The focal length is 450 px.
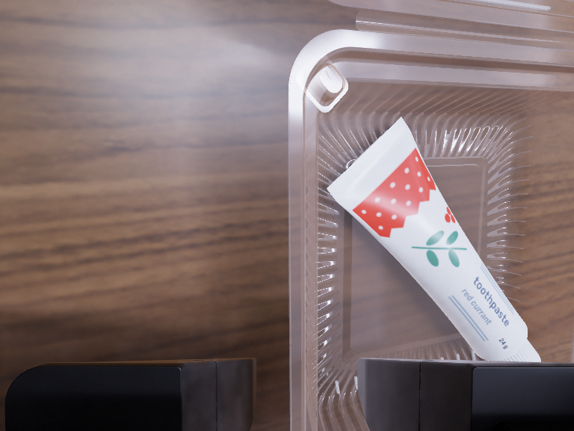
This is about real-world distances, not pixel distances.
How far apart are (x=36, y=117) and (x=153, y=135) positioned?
1.27 inches

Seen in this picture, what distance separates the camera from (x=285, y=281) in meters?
0.164

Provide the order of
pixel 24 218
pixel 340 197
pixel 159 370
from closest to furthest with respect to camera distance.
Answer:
pixel 159 370 < pixel 24 218 < pixel 340 197

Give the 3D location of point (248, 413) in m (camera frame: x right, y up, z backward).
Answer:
(-0.011, -0.054, -0.122)

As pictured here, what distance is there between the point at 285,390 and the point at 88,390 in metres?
0.110

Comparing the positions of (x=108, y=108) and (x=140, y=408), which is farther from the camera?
(x=108, y=108)

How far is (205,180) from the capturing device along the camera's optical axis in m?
0.147

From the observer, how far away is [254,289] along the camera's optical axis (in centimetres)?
16.0

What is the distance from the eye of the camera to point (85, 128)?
0.132 metres

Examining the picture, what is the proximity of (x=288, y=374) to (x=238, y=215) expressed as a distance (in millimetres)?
65

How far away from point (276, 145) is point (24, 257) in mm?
86

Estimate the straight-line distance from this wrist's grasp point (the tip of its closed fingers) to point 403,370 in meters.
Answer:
0.050

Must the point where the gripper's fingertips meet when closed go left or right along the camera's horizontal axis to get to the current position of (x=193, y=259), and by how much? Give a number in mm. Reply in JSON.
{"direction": "left", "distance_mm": 38}

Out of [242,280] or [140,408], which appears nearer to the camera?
[140,408]

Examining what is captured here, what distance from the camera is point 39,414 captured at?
0.073 m

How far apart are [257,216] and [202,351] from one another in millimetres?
51

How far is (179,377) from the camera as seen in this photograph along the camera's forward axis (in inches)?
2.85

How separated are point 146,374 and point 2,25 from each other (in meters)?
0.106

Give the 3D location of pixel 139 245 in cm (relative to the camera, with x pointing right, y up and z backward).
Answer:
(-4.7, -0.9, -14.3)

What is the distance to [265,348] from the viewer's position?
0.165 metres

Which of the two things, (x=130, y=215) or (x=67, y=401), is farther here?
(x=130, y=215)

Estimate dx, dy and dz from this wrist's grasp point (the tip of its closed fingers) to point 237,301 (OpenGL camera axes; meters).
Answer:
(-0.024, 0.019, -0.015)

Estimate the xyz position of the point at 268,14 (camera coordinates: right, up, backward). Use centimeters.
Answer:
(-0.6, 6.6, -14.7)

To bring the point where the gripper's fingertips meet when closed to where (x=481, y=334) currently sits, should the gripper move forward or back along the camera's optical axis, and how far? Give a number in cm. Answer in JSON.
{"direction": "forward", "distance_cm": 3.1}

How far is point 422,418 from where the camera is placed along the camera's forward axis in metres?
0.091

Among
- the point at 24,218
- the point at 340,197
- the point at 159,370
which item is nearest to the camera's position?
the point at 159,370

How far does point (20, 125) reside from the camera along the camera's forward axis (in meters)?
0.126
